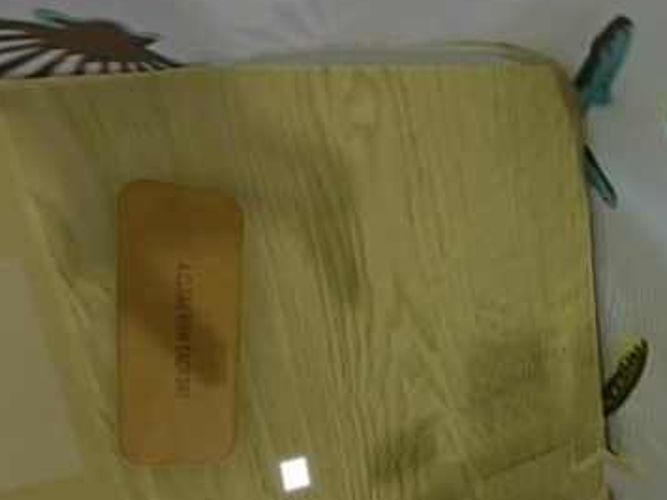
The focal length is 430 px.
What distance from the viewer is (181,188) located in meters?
0.262

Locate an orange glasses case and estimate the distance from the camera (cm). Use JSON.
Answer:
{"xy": [166, 286], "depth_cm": 25.2}

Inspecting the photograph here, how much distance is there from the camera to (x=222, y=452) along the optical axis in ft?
0.806

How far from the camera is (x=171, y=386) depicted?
9.66 inches

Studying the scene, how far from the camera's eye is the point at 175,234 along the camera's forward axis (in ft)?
0.845

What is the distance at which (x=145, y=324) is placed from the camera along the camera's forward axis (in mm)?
248

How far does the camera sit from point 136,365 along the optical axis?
0.244 metres

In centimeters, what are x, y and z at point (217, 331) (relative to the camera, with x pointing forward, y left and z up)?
(25.5, 6.7, -5.7)

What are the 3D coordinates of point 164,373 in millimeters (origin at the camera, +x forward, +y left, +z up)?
(246, 95, -79)

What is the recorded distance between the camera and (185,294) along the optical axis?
0.833ft

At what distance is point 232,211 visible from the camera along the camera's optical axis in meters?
0.266
